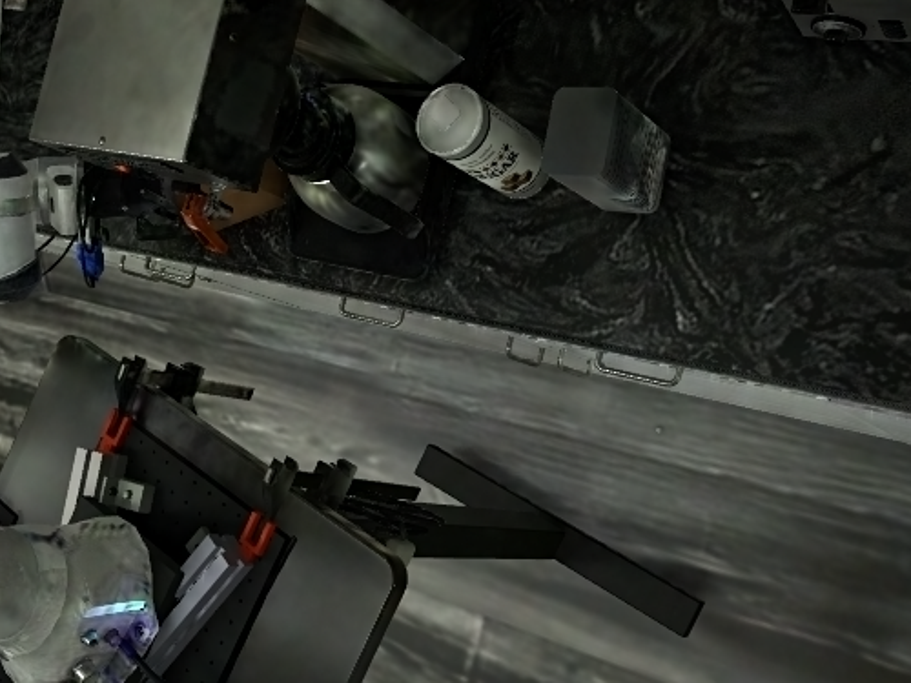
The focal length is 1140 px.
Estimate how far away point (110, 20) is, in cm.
109.7
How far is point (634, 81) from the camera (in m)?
1.278
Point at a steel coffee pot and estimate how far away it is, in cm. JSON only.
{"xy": [356, 184], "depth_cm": 125.2}
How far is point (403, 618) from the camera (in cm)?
231.4
